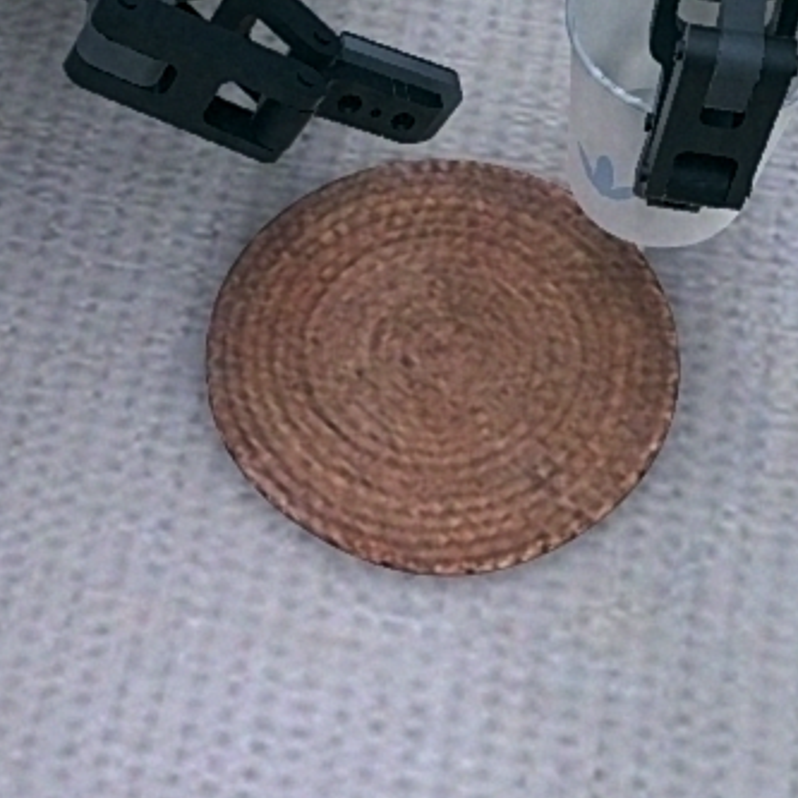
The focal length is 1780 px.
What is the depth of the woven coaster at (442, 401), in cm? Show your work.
True size ≈ 15.6 cm
Edges: (269, 220), (613, 509)
Apparent size = sqrt((613 - 269)^2 + (509 - 220)^2) = 449 px
Distance from the camera = focal length * true size / apparent size = 1780 * 15.6 / 449 = 61.8 cm
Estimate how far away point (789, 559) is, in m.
0.567
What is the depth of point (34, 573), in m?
0.576
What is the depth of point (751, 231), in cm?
62.2
